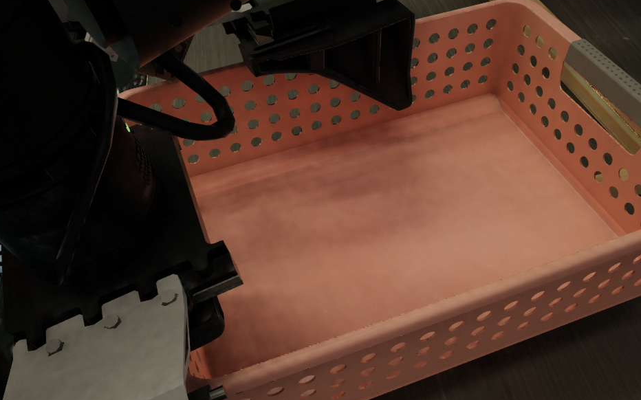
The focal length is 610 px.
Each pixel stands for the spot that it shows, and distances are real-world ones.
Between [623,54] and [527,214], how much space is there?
0.310 m

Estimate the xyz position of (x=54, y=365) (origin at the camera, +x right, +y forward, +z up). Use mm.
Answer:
(-84, 194, -52)

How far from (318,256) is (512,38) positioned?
21.3cm

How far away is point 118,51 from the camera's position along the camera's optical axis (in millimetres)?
199

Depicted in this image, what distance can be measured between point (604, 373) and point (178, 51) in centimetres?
32.8

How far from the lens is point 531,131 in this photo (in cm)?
44.7

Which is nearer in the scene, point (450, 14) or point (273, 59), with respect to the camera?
point (273, 59)

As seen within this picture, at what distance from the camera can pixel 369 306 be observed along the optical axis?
361 millimetres

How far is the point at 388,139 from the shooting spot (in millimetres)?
457

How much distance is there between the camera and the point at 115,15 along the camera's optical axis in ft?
0.553

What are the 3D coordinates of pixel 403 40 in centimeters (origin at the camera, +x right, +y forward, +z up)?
(5.0, 37.2, 9.7)

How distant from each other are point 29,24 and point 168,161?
0.094m

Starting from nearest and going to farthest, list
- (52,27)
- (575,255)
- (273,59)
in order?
1. (52,27)
2. (575,255)
3. (273,59)

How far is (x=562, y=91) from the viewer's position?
407mm

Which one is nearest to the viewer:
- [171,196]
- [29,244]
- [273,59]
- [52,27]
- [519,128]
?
[52,27]

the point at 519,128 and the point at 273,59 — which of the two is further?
the point at 519,128

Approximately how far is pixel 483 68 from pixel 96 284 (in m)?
0.340

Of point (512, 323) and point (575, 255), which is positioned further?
point (512, 323)

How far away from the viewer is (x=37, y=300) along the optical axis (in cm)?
21.5

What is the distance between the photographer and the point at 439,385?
39.5 cm

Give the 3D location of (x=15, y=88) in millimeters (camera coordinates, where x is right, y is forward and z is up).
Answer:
(-78, 157, 29)

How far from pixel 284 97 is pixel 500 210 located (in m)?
0.162

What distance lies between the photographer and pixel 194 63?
642 mm
